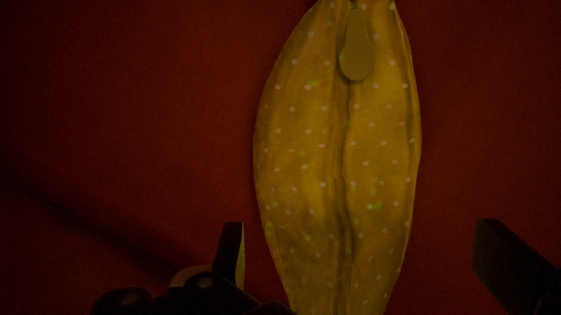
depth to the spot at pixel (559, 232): 265 mm
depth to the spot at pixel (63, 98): 237 mm
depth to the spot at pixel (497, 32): 212 mm
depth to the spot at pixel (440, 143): 239 mm
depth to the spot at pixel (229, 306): 102 mm
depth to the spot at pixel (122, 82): 230 mm
